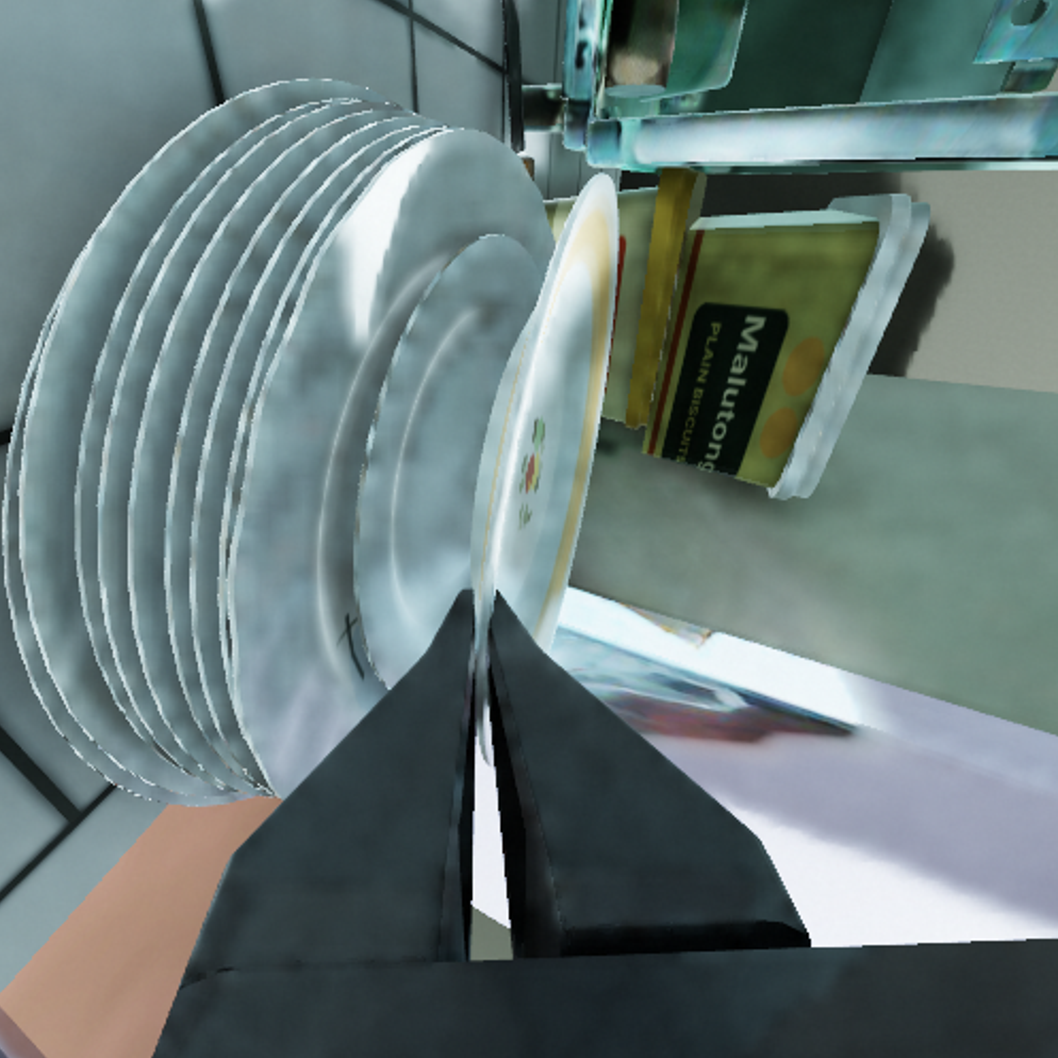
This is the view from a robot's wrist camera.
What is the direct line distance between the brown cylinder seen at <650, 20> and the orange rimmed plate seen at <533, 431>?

Close to 26.4 cm.

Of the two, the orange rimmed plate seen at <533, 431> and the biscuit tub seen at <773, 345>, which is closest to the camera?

The orange rimmed plate is closer to the camera.

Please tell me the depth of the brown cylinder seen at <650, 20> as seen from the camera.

Somewhere near 26.1 cm.

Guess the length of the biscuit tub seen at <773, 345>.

Roughly 19.1 cm at its longest.

